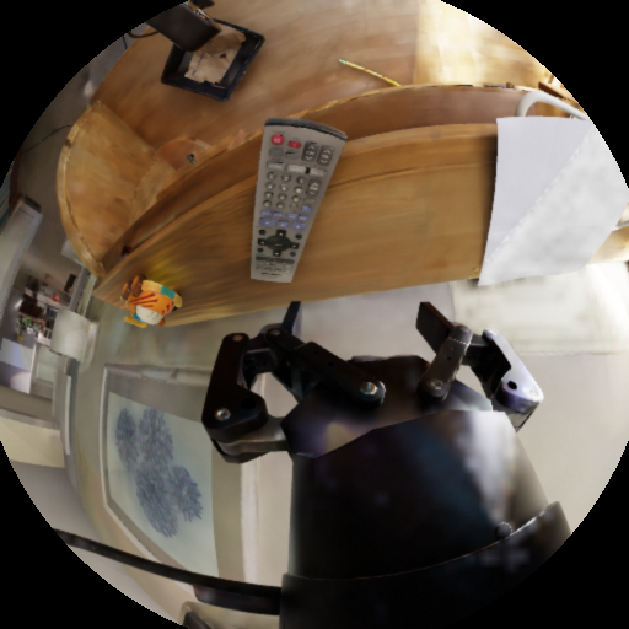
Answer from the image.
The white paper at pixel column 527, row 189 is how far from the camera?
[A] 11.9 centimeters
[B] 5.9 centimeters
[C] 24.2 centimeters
[A] 11.9 centimeters
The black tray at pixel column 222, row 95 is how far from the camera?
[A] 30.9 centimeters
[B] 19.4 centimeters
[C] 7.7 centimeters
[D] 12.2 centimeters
[A] 30.9 centimeters
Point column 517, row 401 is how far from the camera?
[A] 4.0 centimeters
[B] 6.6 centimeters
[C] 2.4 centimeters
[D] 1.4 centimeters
[B] 6.6 centimeters
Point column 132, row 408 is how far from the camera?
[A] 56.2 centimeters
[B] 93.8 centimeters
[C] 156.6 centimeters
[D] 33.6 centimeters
[A] 56.2 centimeters
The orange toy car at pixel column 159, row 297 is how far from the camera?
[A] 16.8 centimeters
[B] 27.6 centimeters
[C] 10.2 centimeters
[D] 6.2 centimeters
[B] 27.6 centimeters
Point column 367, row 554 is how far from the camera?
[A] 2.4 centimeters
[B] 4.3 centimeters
[A] 2.4 centimeters
